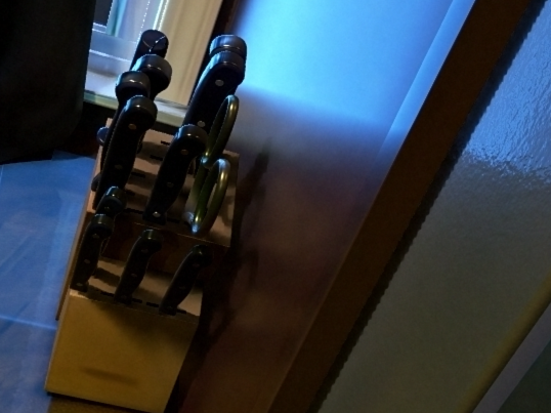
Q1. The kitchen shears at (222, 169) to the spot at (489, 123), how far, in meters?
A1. 0.189

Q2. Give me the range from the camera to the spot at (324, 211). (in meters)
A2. 0.448

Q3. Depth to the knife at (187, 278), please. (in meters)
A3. 0.565

